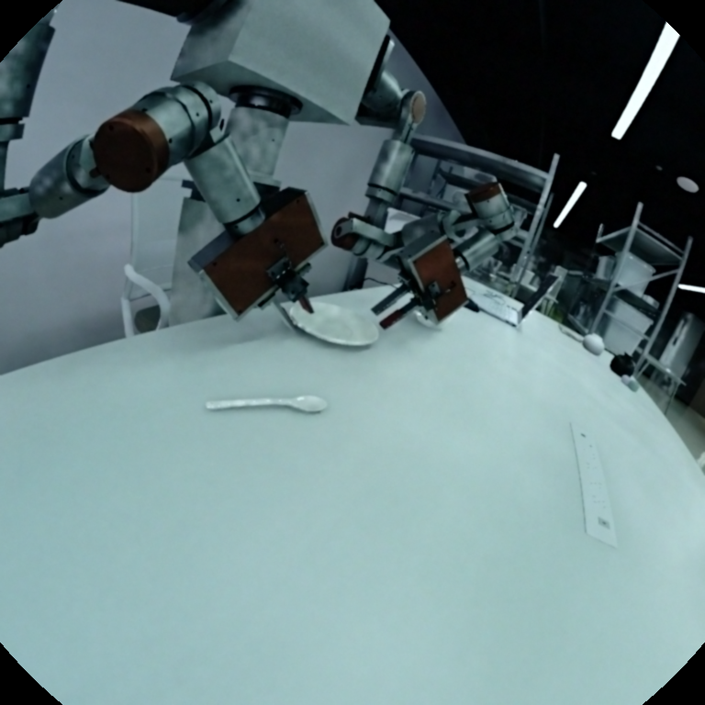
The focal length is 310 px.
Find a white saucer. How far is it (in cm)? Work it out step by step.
Pixel: (361, 332)
Endpoints: (291, 309), (377, 337)
Size in the image = √((377 - 291)² + (337 - 309)²) = 90 px
Physical size ≈ 14.6 cm
Depth = focal length · physical size / size in the image = 310 · 14.6 / 90 = 50.3 cm
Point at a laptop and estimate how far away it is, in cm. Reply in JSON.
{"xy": [511, 319], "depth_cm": 106.9}
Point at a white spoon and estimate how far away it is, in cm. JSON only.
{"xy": [310, 402], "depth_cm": 32.8}
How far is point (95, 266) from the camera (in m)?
1.048
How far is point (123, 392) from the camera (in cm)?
24.7
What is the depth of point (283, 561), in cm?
17.0
